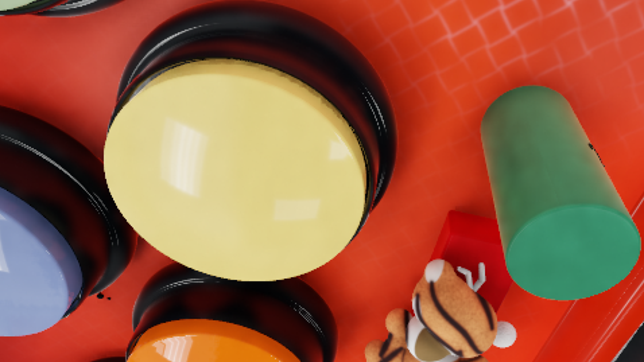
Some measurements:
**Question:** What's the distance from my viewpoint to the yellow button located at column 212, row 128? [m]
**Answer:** Depth: 0.127 m.

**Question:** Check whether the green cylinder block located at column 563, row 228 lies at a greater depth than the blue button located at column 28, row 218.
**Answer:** No.

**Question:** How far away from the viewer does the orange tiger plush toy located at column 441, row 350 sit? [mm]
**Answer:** The depth is 173 mm.

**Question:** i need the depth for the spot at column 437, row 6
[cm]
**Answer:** 13.8 cm.

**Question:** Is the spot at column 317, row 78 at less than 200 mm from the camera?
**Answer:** Yes.

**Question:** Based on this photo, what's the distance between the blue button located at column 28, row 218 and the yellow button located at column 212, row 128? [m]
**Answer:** Roughly 0.077 m in a straight line.

